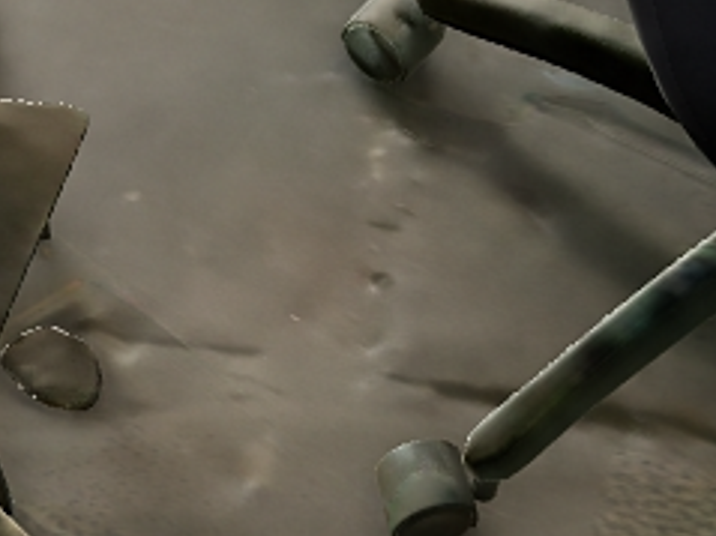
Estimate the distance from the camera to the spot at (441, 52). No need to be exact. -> 246cm
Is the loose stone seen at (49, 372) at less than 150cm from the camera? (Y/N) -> N
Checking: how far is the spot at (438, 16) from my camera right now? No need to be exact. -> 238cm
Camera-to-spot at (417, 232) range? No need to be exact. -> 237cm
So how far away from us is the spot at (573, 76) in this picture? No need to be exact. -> 245cm
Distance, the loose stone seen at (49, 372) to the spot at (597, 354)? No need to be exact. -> 35cm
